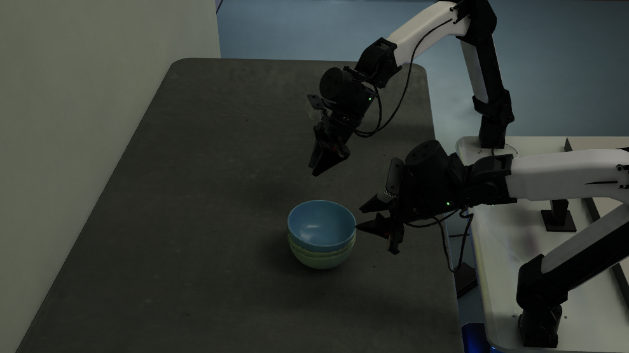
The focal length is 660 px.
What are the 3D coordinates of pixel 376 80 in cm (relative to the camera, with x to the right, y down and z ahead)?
(11.6, -18.1, 124.4)

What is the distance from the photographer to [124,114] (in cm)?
163.5

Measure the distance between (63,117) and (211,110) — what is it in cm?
53.7

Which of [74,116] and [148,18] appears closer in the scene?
[74,116]

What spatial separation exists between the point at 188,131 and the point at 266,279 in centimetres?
58.0

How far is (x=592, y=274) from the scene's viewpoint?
1.01 meters

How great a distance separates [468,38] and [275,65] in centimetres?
75.8

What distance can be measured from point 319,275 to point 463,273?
3.715 feet

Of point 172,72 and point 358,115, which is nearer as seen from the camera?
point 358,115

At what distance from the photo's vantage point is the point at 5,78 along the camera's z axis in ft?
3.54

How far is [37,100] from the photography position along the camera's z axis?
119.0cm

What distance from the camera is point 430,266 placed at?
129.2 cm

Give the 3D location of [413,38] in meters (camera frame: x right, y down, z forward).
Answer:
(0.189, -0.265, 1.262)

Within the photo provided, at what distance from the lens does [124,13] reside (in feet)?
5.27

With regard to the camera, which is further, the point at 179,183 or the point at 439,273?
the point at 179,183

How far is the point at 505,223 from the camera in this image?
1393mm

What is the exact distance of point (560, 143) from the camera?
63.72 inches
